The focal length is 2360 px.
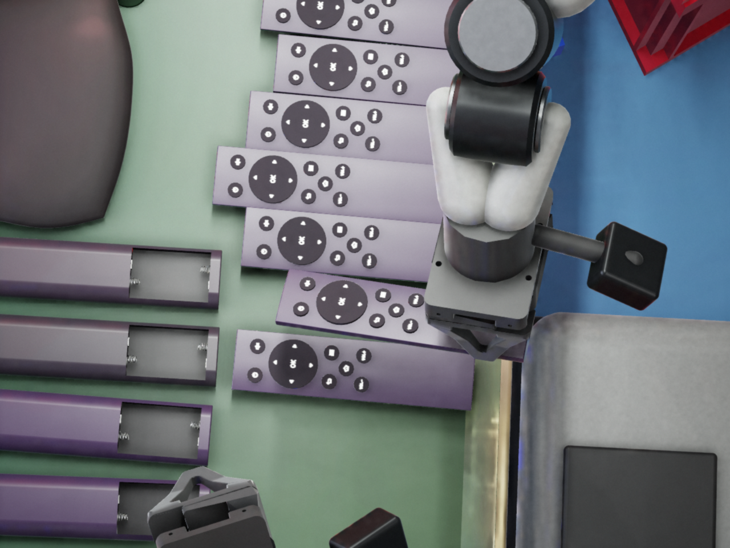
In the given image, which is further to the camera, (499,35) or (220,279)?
(220,279)

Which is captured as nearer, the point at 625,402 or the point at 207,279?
the point at 207,279

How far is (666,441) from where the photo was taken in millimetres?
2294

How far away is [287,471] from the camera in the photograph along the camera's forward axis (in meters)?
1.644

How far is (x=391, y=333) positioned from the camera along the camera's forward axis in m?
1.561

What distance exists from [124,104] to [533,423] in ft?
2.511

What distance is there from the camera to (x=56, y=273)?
1.645 m

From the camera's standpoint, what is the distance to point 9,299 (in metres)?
1.658

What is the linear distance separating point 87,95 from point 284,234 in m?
0.171

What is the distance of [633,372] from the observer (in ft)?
7.564

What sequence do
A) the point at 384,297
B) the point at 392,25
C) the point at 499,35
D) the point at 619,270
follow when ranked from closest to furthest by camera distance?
the point at 499,35 → the point at 619,270 → the point at 384,297 → the point at 392,25

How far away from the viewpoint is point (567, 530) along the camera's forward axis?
2.267 m

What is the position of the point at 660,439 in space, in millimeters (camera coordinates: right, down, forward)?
(287, 161, 2294)

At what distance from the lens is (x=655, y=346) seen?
91.02 inches

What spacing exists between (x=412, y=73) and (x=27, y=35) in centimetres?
27.4

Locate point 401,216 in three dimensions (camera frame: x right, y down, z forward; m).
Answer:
(0.026, -0.040, 1.666)

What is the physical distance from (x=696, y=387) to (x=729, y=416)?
0.042 metres
